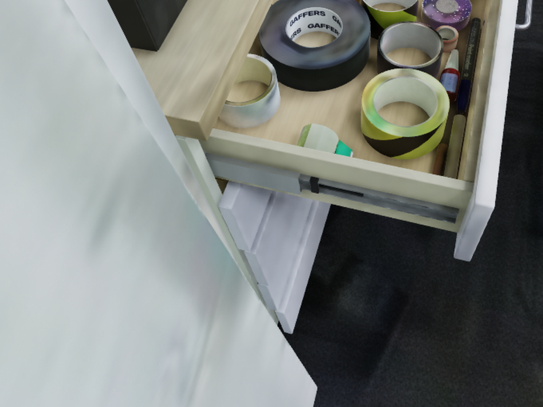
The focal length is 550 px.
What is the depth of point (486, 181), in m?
0.546
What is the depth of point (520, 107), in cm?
160.7
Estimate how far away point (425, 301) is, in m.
1.303
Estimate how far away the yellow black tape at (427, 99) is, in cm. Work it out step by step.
Physical size ≈ 11.8 cm
Edges: (405, 68), (405, 159)
Size in pixels = 159 - 68 = 91 px
Depth = focal length × physical size / size in pixels = 550 × 11.8 / 91 = 71.3 cm
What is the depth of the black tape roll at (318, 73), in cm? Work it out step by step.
Physical size ≈ 15.2 cm
Edges: (259, 40), (369, 40)
Size in pixels = 369 - 259 = 110 px
Depth = focal length × physical size / size in pixels = 550 × 15.2 / 110 = 76.0 cm
